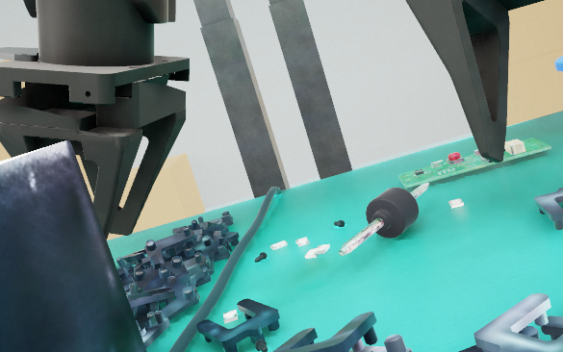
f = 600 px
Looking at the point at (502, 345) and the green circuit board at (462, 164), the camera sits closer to the point at (502, 345).
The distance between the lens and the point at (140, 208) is 13.4 inches.
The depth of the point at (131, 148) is 10.9 inches.
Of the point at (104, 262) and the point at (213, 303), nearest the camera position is the point at (104, 262).
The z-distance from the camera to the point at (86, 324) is 6.5 inches.
